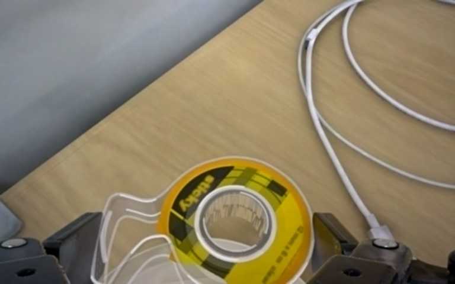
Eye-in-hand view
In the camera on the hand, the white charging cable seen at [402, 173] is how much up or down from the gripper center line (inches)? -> up 0.2 inches
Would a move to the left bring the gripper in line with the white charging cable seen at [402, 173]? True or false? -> false
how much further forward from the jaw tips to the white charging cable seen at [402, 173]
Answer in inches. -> about 4.6 inches
